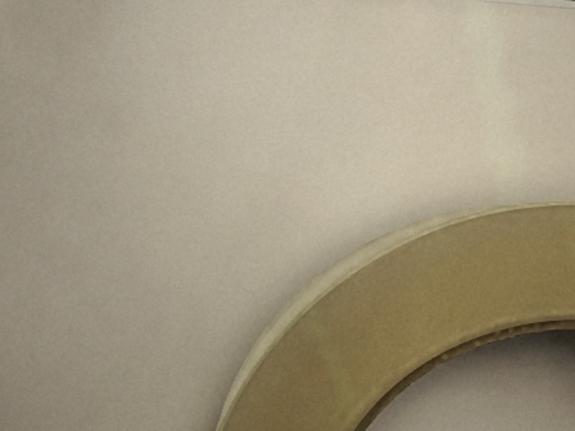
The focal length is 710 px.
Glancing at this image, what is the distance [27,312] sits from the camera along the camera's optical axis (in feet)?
0.428

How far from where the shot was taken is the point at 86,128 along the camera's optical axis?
13.1 cm

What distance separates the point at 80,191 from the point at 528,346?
0.288 feet

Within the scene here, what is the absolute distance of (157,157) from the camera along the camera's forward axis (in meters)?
0.131

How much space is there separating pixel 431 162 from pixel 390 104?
0.013 meters

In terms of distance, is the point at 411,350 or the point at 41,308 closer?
the point at 411,350

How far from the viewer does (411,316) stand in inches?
4.18

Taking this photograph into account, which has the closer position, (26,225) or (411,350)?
(411,350)

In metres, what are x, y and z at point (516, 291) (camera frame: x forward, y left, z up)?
(0.106, -0.034, -0.011)

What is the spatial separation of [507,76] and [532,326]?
50 mm

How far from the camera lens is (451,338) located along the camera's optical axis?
0.349ft

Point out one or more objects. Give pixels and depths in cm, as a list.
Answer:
- beige tape (556, 264): 10.7 cm

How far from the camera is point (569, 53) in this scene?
0.132m

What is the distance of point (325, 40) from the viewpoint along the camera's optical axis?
0.132 metres

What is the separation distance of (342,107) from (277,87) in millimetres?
12

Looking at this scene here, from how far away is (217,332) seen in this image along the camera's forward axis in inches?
5.15

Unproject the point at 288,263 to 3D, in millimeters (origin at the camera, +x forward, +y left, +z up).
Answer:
(131, 0, -9)
